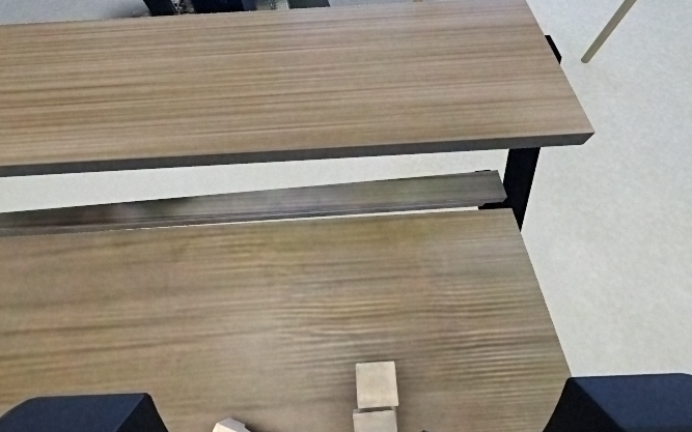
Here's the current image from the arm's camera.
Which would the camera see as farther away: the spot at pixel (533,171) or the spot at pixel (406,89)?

the spot at pixel (533,171)

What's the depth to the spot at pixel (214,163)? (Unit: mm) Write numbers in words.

two hundred forty millimetres

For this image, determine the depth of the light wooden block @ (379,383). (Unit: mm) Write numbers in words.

two hundred thirty-six millimetres

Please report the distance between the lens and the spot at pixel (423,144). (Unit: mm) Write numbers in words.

two hundred thirty-five millimetres

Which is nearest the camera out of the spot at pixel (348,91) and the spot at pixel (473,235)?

the spot at pixel (348,91)

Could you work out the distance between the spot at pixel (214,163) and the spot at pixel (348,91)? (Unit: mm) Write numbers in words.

one hundred thirteen millimetres

